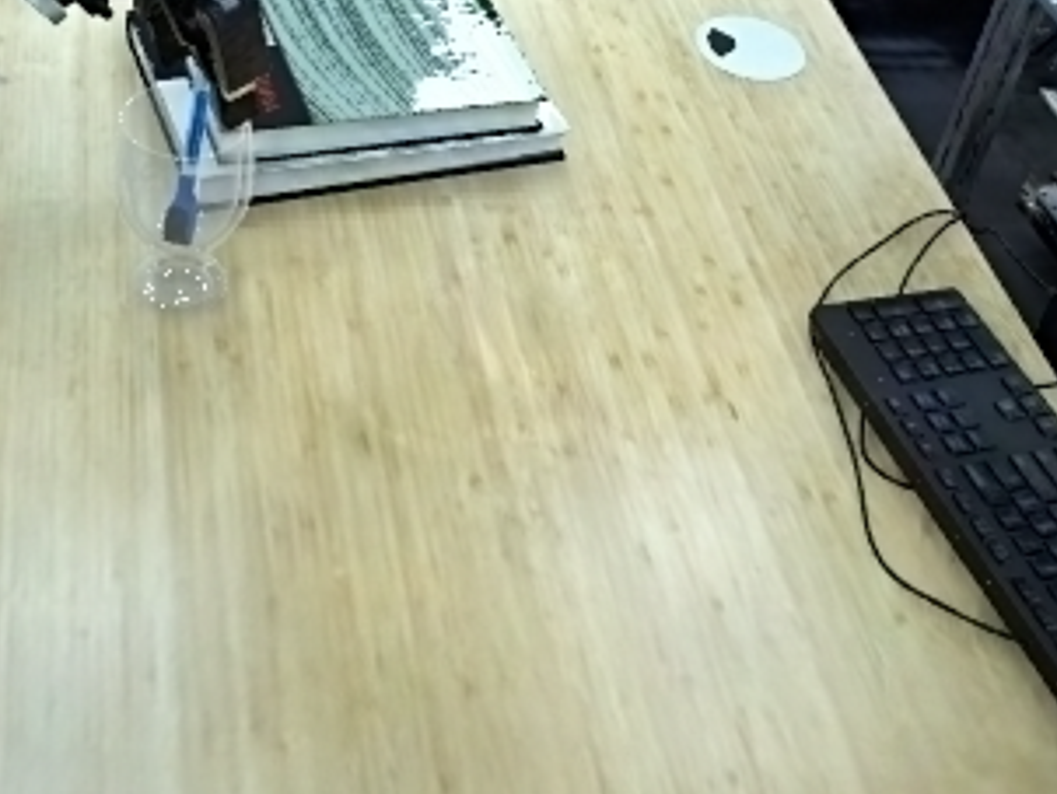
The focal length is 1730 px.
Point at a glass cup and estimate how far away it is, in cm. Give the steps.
Pixel: (183, 208)
Edge pixels: (182, 81), (182, 313)
Apparent size = 313 - 81 = 232 px
Real size: about 15.1 cm
Depth = focal length * real size / apparent size = 1730 * 15.1 / 232 = 112.6 cm
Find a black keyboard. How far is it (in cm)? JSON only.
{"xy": [971, 428], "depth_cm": 109.7}
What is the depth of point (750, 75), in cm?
141.6
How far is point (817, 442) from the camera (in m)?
1.10
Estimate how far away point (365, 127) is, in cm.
121.5
